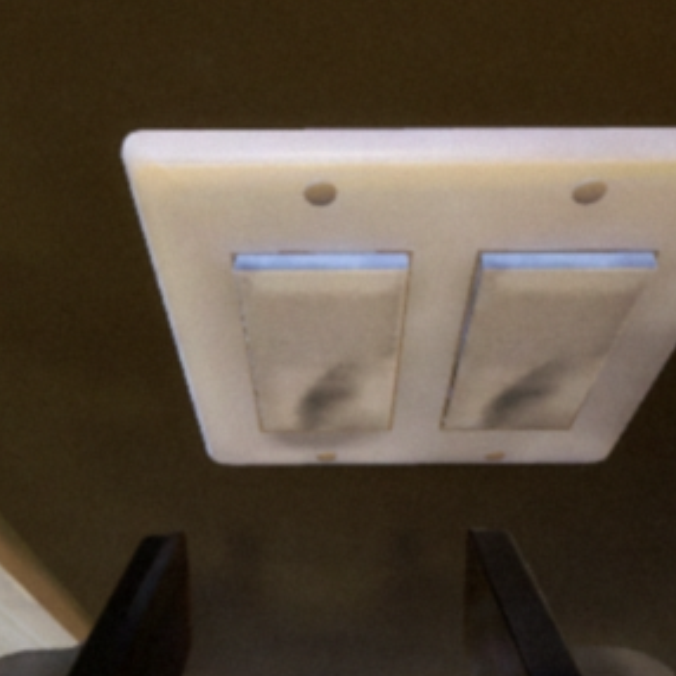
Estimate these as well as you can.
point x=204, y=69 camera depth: 11 cm
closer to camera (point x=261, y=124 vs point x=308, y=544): point x=261, y=124
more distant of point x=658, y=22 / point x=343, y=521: point x=343, y=521
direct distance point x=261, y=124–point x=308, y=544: 18 cm
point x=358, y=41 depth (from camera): 11 cm
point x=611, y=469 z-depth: 22 cm
